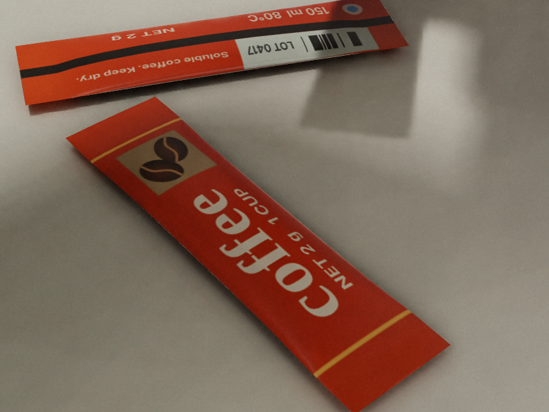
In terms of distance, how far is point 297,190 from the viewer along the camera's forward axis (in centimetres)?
23.1

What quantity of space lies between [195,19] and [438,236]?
9.9 cm

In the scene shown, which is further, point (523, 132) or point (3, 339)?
point (523, 132)

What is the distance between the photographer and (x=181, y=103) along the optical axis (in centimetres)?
25.3

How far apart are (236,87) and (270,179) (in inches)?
1.37

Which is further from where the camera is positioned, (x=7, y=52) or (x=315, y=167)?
(x=7, y=52)

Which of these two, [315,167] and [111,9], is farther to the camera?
[111,9]

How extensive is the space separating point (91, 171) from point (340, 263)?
0.209 ft

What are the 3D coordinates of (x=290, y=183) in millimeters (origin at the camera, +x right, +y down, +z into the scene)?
(4, -5, 233)

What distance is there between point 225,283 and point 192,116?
0.058 metres

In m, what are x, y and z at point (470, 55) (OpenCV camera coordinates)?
(0.052, -0.040, 0.270)

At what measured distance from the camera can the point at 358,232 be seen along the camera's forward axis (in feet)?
0.729

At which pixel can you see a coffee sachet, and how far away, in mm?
[271, 240], 212 mm

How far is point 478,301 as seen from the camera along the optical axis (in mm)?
208

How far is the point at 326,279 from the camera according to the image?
0.205 m

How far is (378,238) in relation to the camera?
0.725ft

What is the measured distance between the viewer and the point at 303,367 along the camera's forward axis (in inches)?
7.72

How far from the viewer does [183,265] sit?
8.45 inches
